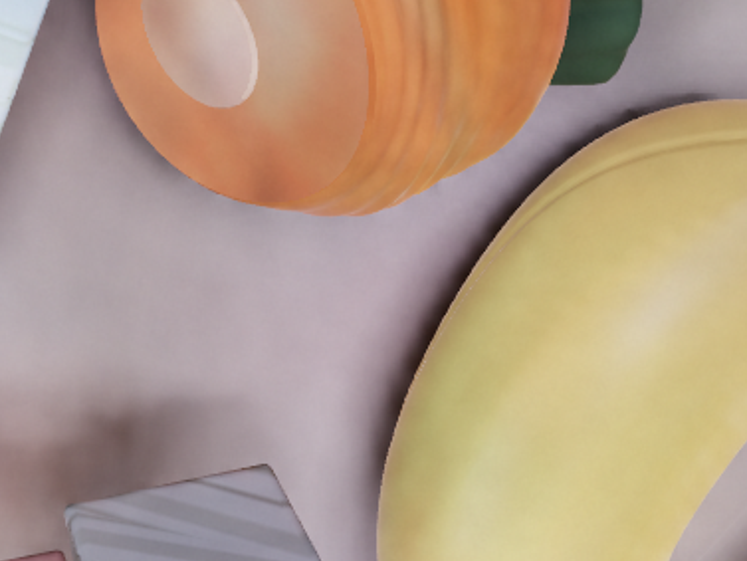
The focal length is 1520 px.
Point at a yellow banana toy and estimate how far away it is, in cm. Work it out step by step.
Pixel: (498, 484)
Opposite edges: (432, 341), (728, 461)
Size in pixels = √((728 − 432)² + (461 − 341)²) = 319 px
Actual size ≈ 3.3 cm
Depth = focal length × actual size ÷ size in pixels = 1520 × 3.3 ÷ 319 = 15.7 cm
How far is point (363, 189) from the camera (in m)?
0.137
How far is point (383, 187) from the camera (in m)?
0.137
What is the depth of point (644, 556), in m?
0.163
